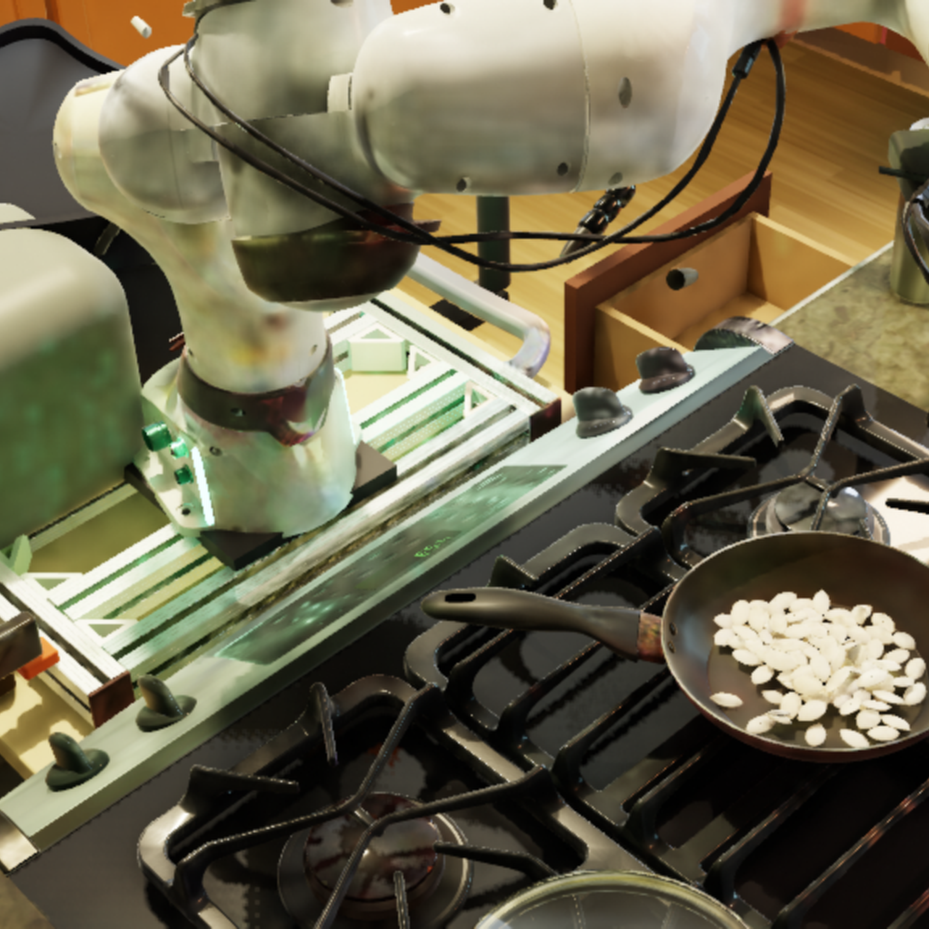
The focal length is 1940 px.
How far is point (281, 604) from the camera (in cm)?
152.0
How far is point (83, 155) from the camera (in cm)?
136.8
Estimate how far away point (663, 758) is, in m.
1.264
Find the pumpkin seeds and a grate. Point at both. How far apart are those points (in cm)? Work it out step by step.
Pumpkin seeds: at (776, 645), depth ≈ 126.7 cm
Grate: at (694, 462), depth ≈ 145.1 cm
Gap in the image plane ≈ 12.2 cm
Depth gap = 145.1 - 126.7 = 18.4 cm
Straight-line distance = √(gap in the image plane² + depth gap²) = √(12.2² + 18.4²) = 22.1 cm
